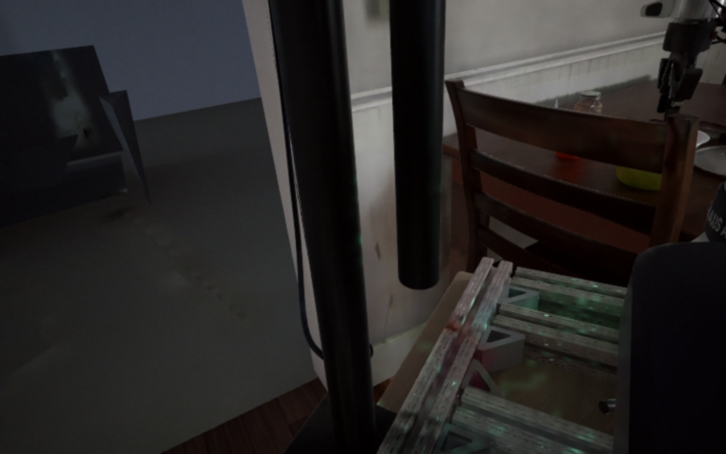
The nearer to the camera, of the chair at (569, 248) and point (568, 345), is point (568, 345).
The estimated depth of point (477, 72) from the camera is 109.0 cm.
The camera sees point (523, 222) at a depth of 81.7 cm.
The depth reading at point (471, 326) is 43.4 cm.
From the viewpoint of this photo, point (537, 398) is 39.4 cm away.
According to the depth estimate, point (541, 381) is 41.0 cm from the camera.
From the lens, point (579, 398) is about 39.0 cm away.
